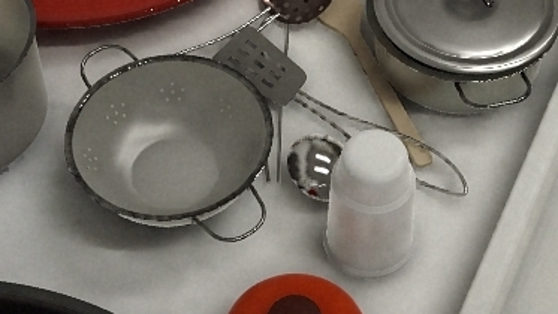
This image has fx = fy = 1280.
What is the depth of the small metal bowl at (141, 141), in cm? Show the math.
Physical size ≈ 9.8 cm
Edge pixels: (69, 117), (266, 161)
Size in pixels = sqrt((266 - 69)^2 + (161 - 117)^2) = 202 px
Depth = focal length * physical size / size in pixels = 1280 * 9.8 / 202 = 62.1 cm
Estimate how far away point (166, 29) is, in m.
0.702
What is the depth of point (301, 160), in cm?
62.4
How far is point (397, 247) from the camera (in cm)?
59.3
